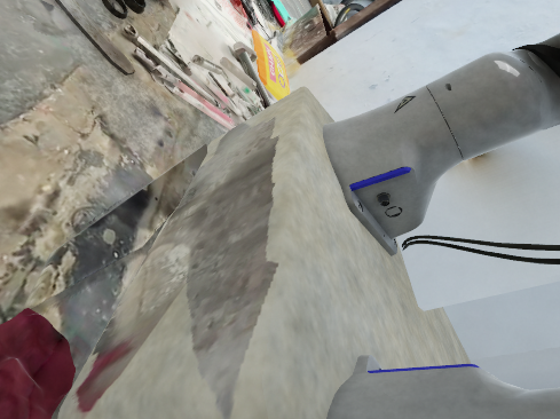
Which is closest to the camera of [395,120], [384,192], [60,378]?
[60,378]

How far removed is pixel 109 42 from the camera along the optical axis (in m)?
0.41

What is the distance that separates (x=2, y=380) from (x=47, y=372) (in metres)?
0.04

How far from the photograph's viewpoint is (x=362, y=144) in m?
0.40

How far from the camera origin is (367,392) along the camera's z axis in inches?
8.69

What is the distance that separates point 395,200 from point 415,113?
0.12 metres

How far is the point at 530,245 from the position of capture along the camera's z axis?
11.86 inches

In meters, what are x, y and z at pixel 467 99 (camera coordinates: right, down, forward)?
(0.211, -0.129, 0.344)

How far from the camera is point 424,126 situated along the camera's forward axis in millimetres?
367

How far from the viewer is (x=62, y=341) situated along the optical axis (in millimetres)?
264

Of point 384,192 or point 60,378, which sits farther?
point 384,192

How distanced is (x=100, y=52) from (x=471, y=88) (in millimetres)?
466

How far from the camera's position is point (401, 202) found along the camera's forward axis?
1.401 ft

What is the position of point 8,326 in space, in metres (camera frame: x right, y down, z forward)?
(-0.191, 0.078, 0.238)

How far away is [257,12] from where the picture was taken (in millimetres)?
1053

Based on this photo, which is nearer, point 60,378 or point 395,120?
point 60,378

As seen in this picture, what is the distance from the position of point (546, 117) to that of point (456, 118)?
0.10 m
